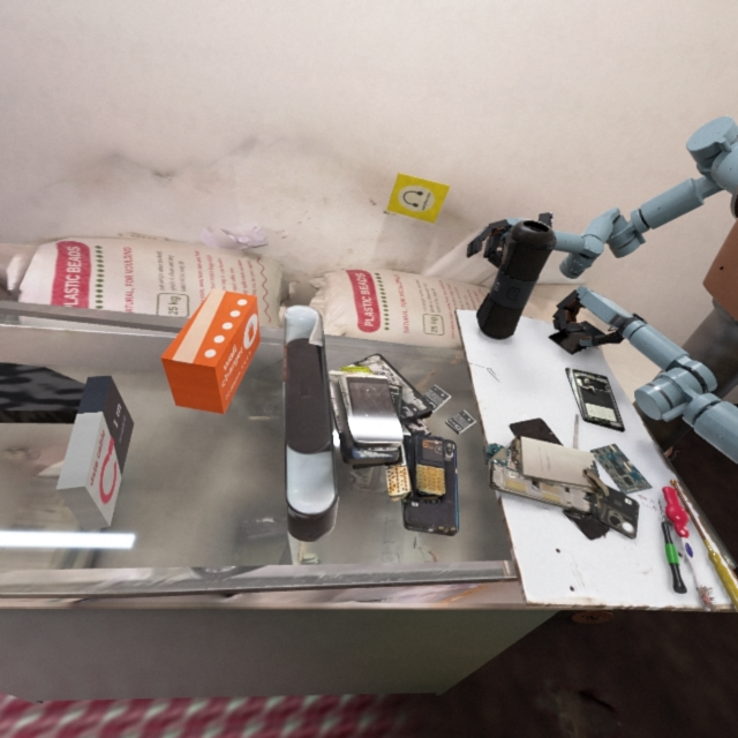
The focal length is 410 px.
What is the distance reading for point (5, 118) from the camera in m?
1.415

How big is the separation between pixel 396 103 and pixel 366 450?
131.4 cm

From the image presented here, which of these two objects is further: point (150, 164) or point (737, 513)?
point (737, 513)

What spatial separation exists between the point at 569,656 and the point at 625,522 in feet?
4.024

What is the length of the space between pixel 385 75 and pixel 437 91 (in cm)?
18.5

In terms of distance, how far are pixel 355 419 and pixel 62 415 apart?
46.0 centimetres

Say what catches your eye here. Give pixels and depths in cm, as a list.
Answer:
- long black case [302, 389]: 66.8 cm
- pink handled toothbrush [671, 506]: 64.9 cm
- white phone [368, 427]: 65.0 cm
- blue-green circuit board [635, 481]: 69.5 cm

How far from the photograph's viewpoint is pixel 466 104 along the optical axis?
1.431 m

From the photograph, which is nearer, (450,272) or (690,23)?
(690,23)

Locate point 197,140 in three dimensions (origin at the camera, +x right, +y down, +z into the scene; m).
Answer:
(-0.618, -0.826, 1.481)

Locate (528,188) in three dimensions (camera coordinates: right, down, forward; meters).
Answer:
(0.638, -0.721, 1.640)

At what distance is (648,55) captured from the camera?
135.2cm

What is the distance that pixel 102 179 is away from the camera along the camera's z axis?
1.564 meters

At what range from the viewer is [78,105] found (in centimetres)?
139.6

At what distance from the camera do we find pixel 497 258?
40.71 inches

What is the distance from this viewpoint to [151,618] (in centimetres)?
69.9

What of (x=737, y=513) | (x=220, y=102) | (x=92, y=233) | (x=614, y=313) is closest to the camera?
(x=614, y=313)

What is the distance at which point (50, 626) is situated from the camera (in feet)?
2.336
